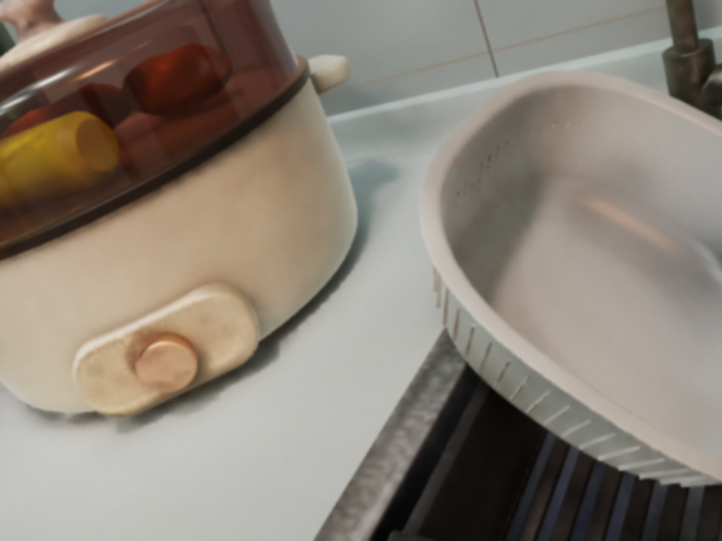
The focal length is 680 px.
Between the spot at pixel (364, 206) and the cream electric steamer at pixel (212, 254), the one that lies farther from the camera is the spot at pixel (364, 206).
Between the spot at pixel (278, 365) and the spot at pixel (365, 184), the one that lies farther from the camera is the spot at pixel (365, 184).
Between the spot at pixel (408, 415) and the white colander at pixel (614, 294), the one that lies farther from the camera is the white colander at pixel (614, 294).
Between the spot at pixel (446, 512) and the spot at pixel (213, 401), the one that lies farther from the camera is the spot at pixel (213, 401).
The estimated depth of the spot at pixel (367, 93) from the camera is 0.740 meters.
